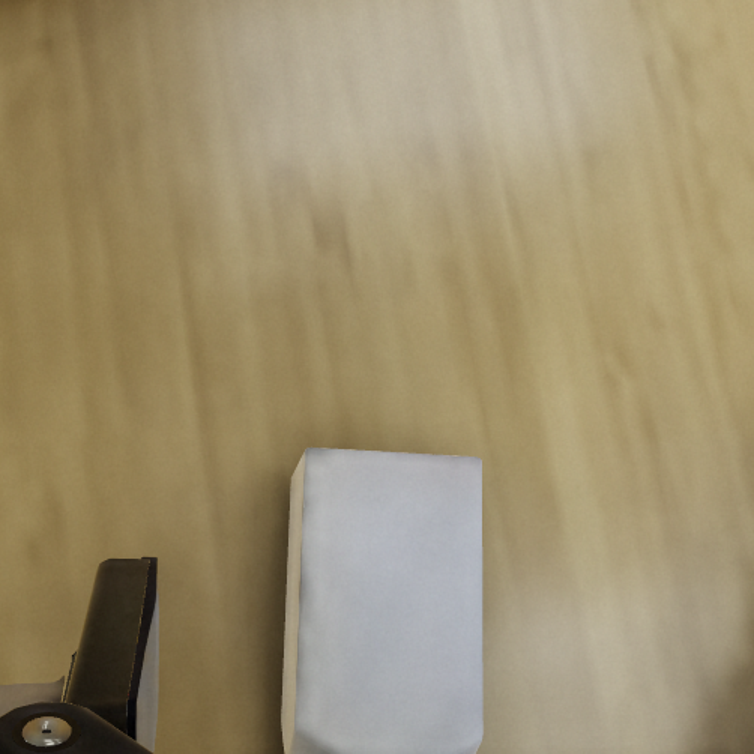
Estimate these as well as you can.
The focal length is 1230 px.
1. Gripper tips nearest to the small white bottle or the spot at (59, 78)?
small white bottle
